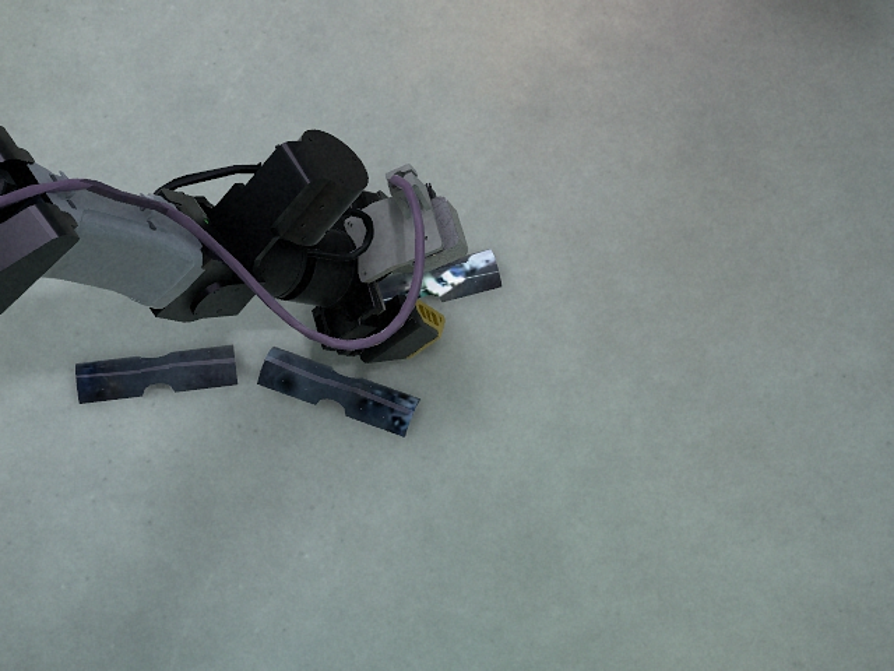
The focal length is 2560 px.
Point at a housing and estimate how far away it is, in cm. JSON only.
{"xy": [112, 375], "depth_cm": 189.2}
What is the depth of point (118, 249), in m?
1.612
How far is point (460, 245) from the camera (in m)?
1.814
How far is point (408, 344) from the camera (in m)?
1.873
